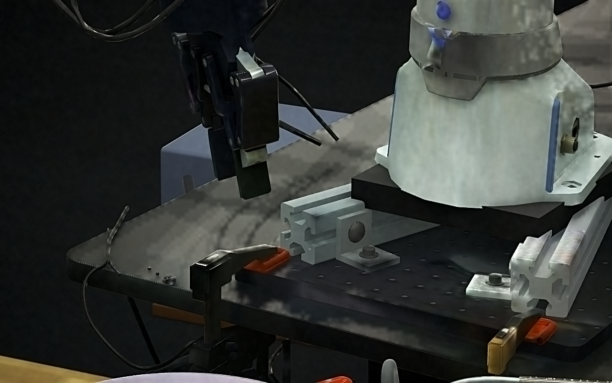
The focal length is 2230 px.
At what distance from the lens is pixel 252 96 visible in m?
1.483

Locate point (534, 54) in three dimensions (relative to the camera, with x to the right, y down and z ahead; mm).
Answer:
(179, -107, 1741)

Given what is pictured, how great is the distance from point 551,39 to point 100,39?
42.3 centimetres

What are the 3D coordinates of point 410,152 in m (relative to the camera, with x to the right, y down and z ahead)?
(0.084, -0.031, 1.788)

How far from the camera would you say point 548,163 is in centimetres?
176.3

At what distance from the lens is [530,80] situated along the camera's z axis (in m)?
1.748

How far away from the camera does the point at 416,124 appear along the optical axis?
5.840 feet

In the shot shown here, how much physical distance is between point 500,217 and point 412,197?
7.9 cm

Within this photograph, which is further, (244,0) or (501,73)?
(501,73)

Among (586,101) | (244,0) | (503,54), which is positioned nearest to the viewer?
(244,0)

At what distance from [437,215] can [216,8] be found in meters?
0.365

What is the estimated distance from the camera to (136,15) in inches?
57.73

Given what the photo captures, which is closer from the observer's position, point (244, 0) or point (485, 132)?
point (244, 0)

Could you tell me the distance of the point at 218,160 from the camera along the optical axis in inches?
62.30

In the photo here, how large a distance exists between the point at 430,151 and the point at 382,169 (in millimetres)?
79

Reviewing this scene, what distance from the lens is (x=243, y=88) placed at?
147.6 cm

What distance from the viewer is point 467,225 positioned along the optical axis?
1.770 m

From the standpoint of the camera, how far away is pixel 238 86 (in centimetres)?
148.0

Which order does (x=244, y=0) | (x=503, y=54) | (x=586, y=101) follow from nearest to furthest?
(x=244, y=0)
(x=503, y=54)
(x=586, y=101)

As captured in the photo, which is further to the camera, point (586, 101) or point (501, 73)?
point (586, 101)

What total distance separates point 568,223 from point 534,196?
0.041 m

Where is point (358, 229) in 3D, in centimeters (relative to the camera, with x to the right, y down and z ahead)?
(4.2, 3.1, 180.5)

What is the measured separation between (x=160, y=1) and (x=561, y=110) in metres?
0.408
